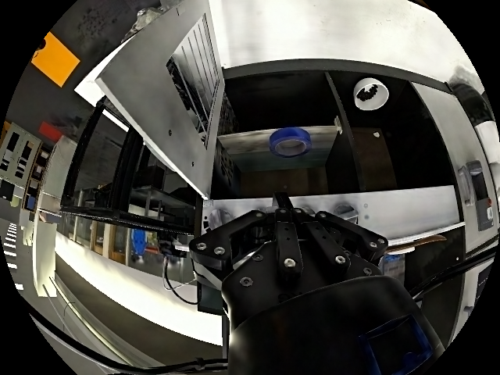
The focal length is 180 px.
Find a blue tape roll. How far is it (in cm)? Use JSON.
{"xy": [282, 151], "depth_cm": 44.2}
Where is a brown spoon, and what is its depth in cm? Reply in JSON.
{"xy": [436, 237], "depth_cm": 18.3}
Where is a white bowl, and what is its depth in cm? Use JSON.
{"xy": [370, 105], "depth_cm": 42.3}
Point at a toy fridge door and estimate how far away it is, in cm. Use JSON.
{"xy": [421, 90], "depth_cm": 29.0}
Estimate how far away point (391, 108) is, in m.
0.449
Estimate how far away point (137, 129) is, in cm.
11.9
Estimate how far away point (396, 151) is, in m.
0.472
